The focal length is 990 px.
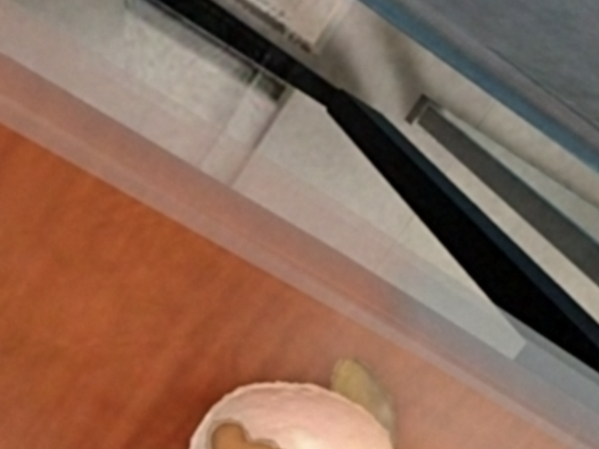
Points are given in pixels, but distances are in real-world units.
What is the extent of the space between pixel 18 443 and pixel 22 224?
0.046 metres

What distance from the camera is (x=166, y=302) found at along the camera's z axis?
183mm

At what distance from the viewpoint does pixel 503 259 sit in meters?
0.558

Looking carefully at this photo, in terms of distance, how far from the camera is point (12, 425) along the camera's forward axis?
185mm

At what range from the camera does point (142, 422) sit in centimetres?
19.2

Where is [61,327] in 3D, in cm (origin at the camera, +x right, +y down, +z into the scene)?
(-4.4, 1.9, 18.0)

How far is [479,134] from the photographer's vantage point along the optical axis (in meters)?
0.930

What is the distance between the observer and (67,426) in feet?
0.618

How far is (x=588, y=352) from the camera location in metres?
0.469

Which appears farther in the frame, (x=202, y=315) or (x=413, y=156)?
(x=413, y=156)

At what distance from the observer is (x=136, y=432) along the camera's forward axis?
0.192 metres

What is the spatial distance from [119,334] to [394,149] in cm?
55.9

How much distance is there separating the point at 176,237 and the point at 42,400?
0.041 meters

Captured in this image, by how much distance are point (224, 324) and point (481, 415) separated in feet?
0.202

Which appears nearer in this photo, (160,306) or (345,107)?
(160,306)

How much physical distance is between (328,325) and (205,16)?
658 mm

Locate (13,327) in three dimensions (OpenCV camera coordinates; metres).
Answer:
(-0.052, 0.019, 0.178)

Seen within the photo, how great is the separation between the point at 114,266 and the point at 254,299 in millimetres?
27

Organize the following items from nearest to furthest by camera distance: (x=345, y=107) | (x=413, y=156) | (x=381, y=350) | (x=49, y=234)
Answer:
1. (x=49, y=234)
2. (x=381, y=350)
3. (x=413, y=156)
4. (x=345, y=107)

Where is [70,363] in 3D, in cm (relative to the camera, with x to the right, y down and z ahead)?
(-4.3, 2.6, 18.3)

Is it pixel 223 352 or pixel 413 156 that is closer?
pixel 223 352

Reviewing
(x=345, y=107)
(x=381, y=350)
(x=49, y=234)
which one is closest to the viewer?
(x=49, y=234)

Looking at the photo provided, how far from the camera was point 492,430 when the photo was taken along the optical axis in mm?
213
